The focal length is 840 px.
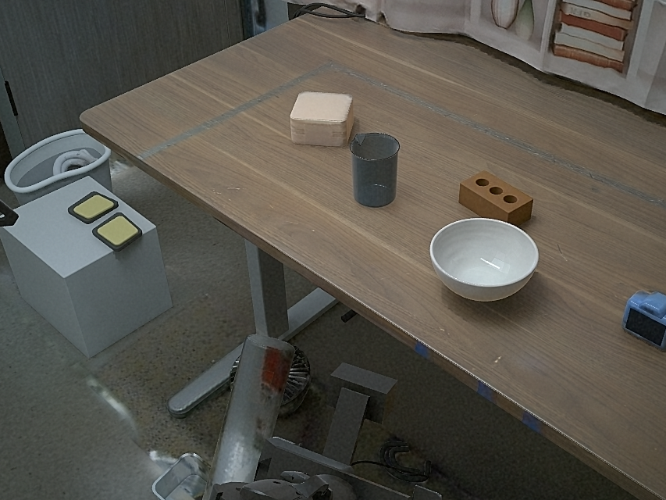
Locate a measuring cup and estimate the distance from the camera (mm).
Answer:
[380,169], 1261 mm

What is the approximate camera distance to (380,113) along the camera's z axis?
60.40 inches

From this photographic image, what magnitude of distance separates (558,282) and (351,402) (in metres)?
0.673

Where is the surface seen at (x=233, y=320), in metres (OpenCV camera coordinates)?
(-0.280, 0.200, 2.372)

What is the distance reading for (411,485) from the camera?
1.938m

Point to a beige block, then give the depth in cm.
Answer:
(310, 119), 142.6 cm

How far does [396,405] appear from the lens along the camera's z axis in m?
2.119

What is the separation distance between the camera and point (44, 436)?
2.077 meters

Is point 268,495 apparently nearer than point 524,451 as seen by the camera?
Yes

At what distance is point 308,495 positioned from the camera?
1.587ft

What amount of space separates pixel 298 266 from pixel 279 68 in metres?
0.601

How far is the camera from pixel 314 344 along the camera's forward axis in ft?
7.513

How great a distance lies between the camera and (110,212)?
7.501ft

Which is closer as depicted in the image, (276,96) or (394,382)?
(394,382)

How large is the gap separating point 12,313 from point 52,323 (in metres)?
0.152

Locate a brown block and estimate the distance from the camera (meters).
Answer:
(488,204), 1.261 meters

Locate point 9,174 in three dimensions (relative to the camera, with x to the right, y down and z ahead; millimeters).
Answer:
(-929, -217, 2401)

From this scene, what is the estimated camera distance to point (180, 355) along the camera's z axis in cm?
227.6

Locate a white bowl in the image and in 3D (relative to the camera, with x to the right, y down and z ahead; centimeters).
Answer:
[487,257], at (21.8, 1.0, 118.9)

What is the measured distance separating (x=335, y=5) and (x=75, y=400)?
1.186 m

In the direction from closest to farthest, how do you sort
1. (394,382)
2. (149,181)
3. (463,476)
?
(394,382)
(463,476)
(149,181)
